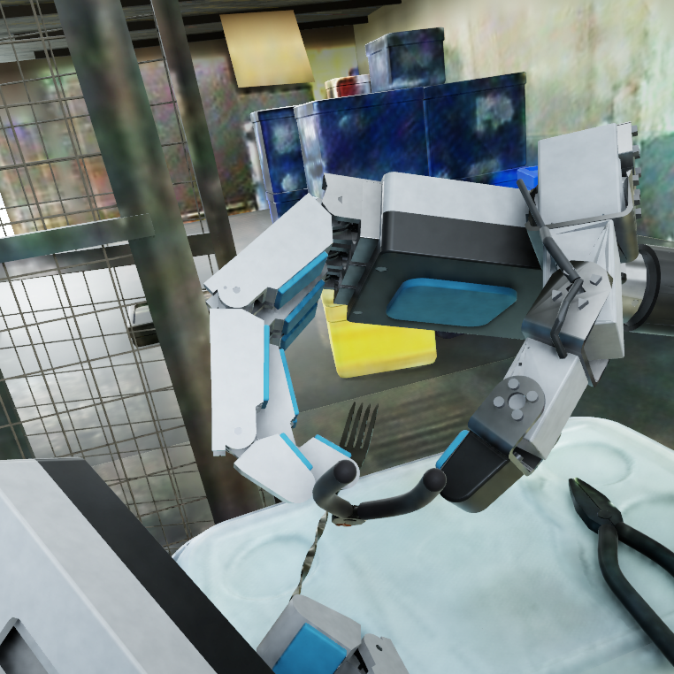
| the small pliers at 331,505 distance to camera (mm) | 241 |
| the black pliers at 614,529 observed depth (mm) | 416 |
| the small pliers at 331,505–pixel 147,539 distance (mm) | 84 |
